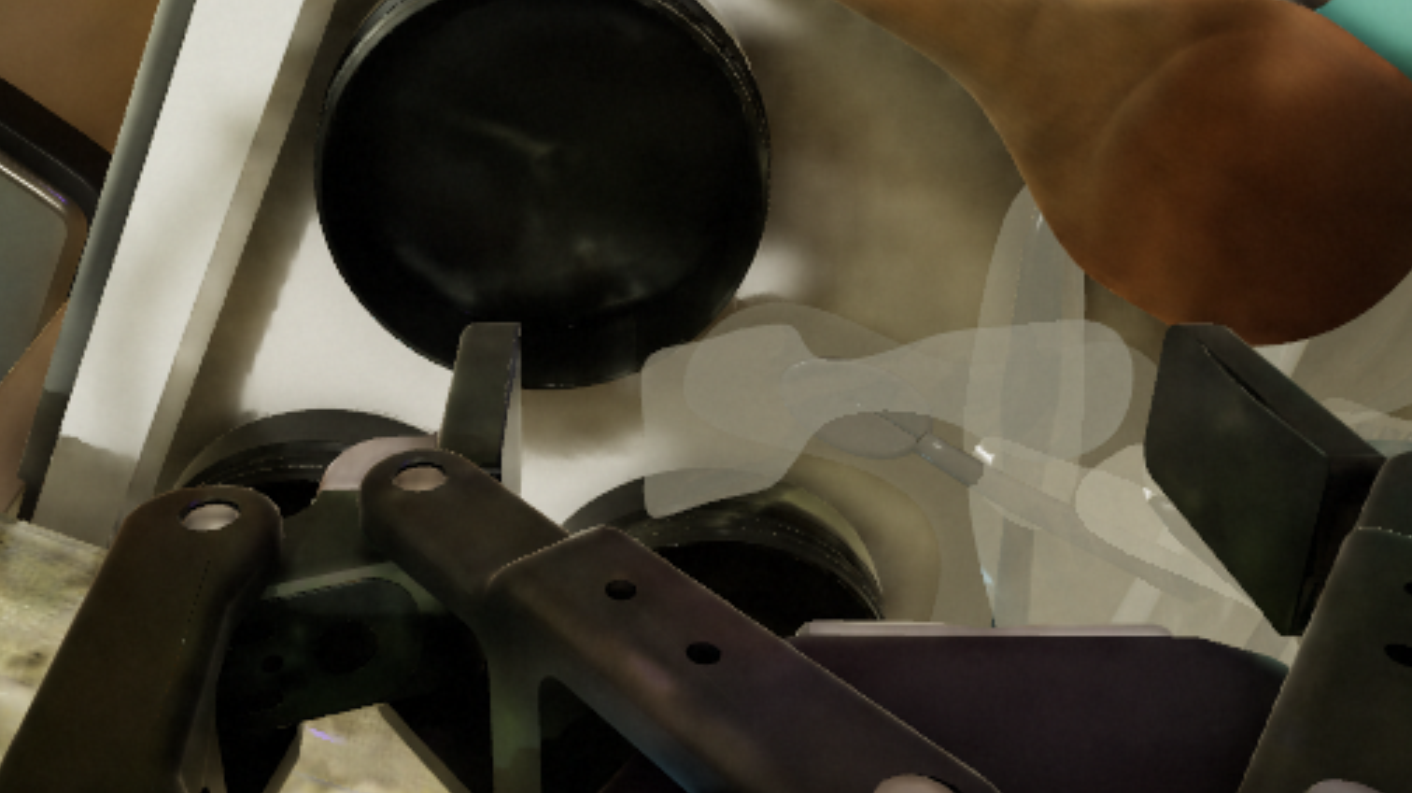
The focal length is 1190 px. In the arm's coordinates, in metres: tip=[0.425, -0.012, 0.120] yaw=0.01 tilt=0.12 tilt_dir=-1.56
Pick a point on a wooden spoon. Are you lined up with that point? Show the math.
Wooden spoon: at (1161, 119)
Going straight down, the gripper lands at: (745, 115)
Gap right in the image ≈ 0.083 m
Gap up in the image ≈ 0.001 m
Image right, in the arm's axes = (cos(yaw), sin(yaw)) = (cos(0.01), sin(0.01)) = (1.000, 0.010)
Image up, in the arm's axes = (-sin(yaw), cos(yaw)) = (-0.010, 1.000)
Move = gap right × image right + gap up × image up = 0.083 × (1.000, 0.010) + 0.001 × (-0.010, 1.000) = (0.083, 0.002) m
Target = tip + move = (0.425, -0.012) + (0.083, 0.002) = (0.508, -0.010) m
Length of the move = √(0.083² + 0.002²) = 0.083 m
Lined up (within 0.02 m)? 0.083 ≥ 0.02, so no
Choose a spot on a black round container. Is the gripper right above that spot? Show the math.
Black round container: at (508, 91)
Going straight down, the gripper lands at: (745, 115)
Gap right in the image ≈ -0.051 m
Gap up in the image ≈ 0.005 m
Image right, in the arm's axes = (cos(yaw), sin(yaw)) = (cos(0.01), sin(0.01)) = (1.000, 0.010)
Image up, in the arm's axes = (-sin(yaw), cos(yaw)) = (-0.010, 1.000)
Move = gap right × image right + gap up × image up = -0.051 × (1.000, 0.010) + 0.005 × (-0.010, 1.000) = (-0.051, 0.004) m
Target = tip + move = (0.425, -0.012) + (-0.051, 0.004) = (0.374, -0.008) m
Length of the move = √((-0.051)² + 0.004²) = 0.051 m
Lined up (within 0.02 m)? 0.051 ≥ 0.02, so no
